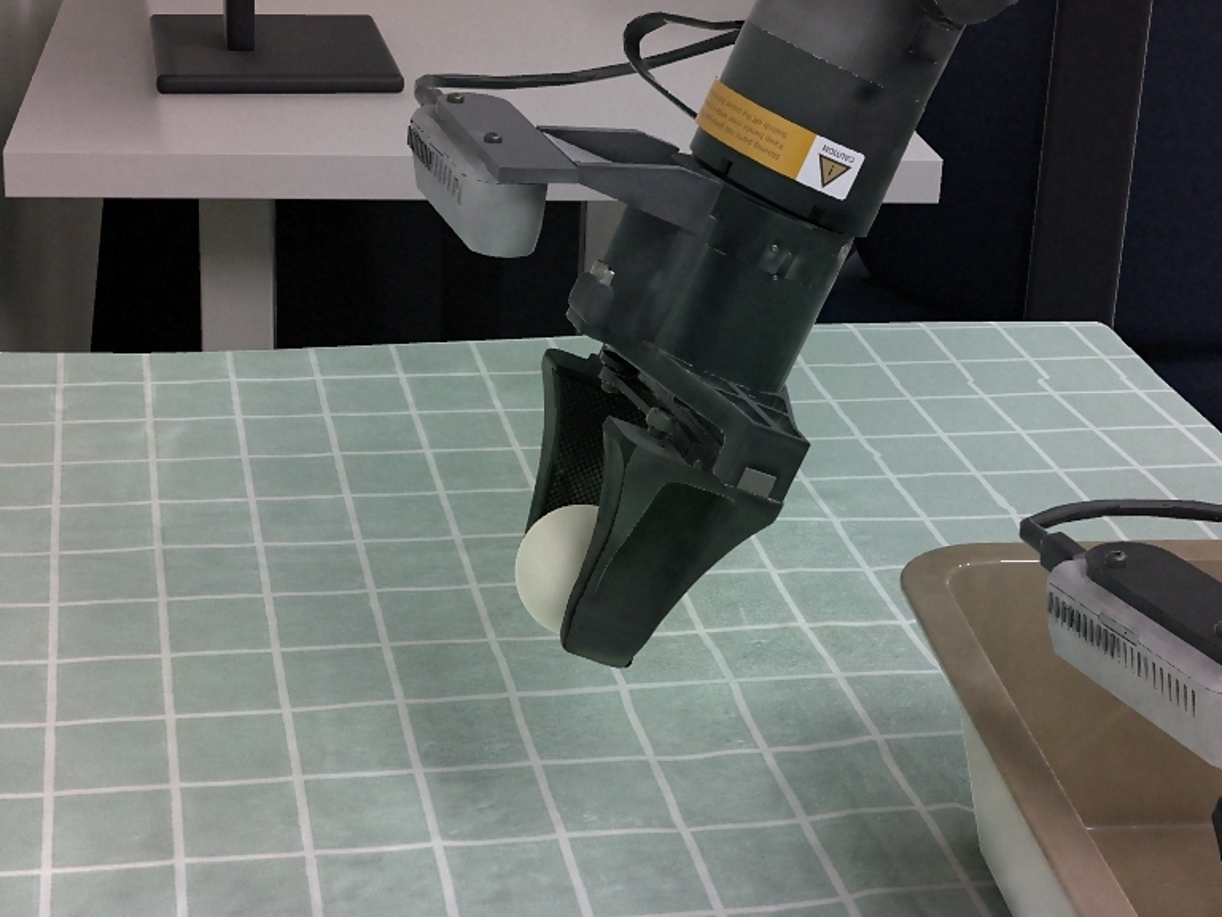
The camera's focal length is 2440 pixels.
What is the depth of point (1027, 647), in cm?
77.5
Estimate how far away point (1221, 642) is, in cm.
56.1
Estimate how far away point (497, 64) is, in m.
1.798
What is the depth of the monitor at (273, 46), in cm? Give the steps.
Actual size ≈ 16.9 cm
Opposite edges: (151, 46), (387, 46)
Size in the image = 387 − 151 = 236 px
Depth = focal length × actual size ÷ size in the image = 2440 × 16.9 ÷ 236 = 174.7 cm
